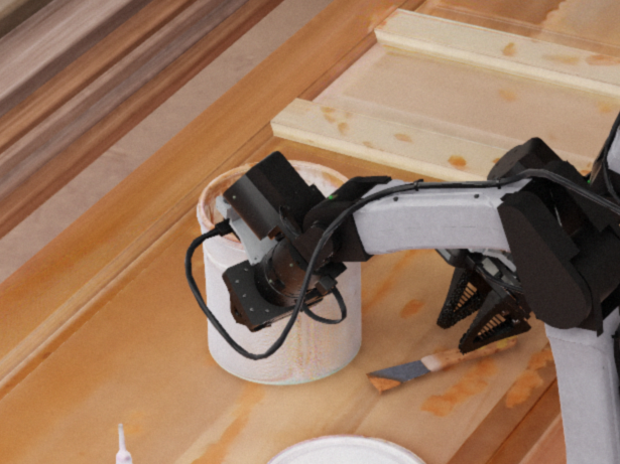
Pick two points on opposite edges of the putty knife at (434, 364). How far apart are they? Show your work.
True size ≈ 17.8 cm
Edges: (372, 383), (517, 341)
Apparent size = √((517 − 372)² + (383 − 341)²) = 151 px
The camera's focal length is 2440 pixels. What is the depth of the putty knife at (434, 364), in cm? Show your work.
Depth = focal length × true size / apparent size = 2440 × 17.8 / 151 = 287.6 cm
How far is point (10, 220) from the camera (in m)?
3.08
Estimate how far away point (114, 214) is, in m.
3.05
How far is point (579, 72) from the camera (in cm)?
327.9
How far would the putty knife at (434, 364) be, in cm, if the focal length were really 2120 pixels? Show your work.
Depth = focal length × true size / apparent size = 2120 × 17.8 / 151 = 249.9 cm
